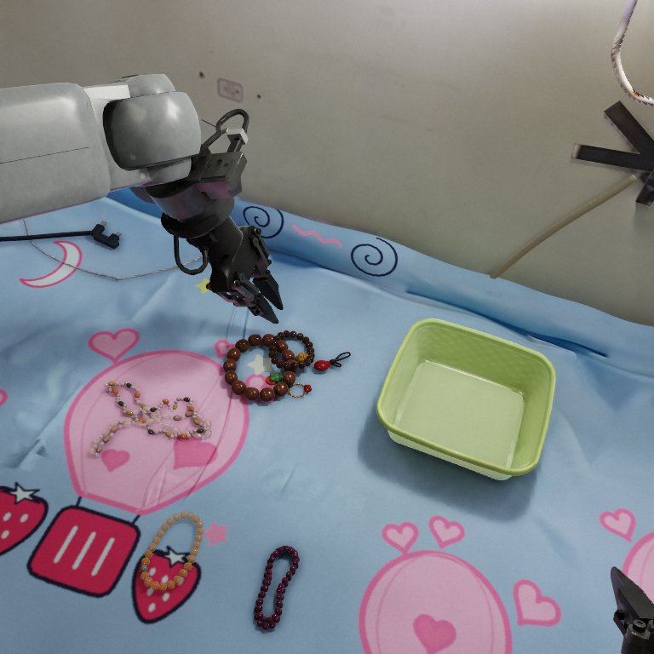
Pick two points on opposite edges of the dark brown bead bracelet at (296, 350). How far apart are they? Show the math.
True size: about 5.8 cm
Opposite edges: (269, 350), (314, 350)
Size in the image = 314 - 269 = 45 px
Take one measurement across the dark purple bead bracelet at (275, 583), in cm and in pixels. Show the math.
True size: about 7.8 cm
Opposite edges: (261, 626), (289, 546)
Size in the image = sqrt((289 - 261)^2 + (626 - 546)^2) = 85 px
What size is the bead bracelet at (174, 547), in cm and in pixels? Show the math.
True size: about 8.3 cm
Opposite edges: (151, 589), (194, 514)
Size in the image = sqrt((194 - 151)^2 + (589 - 514)^2) = 86 px
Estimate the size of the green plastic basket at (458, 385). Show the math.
True size: about 18.6 cm
Opposite edges: (390, 369), (548, 426)
Size in the image = sqrt((548 - 390)^2 + (426 - 369)^2) = 168 px
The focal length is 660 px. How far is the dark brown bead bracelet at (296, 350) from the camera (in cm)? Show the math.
Depth = focal length * true size / size in the image = 660 * 5.8 / 45 = 85.1 cm
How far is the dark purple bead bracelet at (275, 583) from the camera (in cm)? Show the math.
Depth = focal length * true size / size in the image = 660 * 7.8 / 85 = 60.6 cm
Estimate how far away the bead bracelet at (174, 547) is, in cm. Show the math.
Depth = focal length * true size / size in the image = 660 * 8.3 / 86 = 63.7 cm
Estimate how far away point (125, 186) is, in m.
0.589
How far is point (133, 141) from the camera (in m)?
0.581
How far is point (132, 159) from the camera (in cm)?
58.9
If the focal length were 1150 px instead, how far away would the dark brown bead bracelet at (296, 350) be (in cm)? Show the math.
Depth = focal length * true size / size in the image = 1150 * 5.8 / 45 = 148.2 cm
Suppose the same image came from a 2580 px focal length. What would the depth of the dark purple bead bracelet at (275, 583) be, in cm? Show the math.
Depth = focal length * true size / size in the image = 2580 * 7.8 / 85 = 236.8 cm
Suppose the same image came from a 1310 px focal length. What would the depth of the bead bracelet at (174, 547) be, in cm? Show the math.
Depth = focal length * true size / size in the image = 1310 * 8.3 / 86 = 126.4 cm
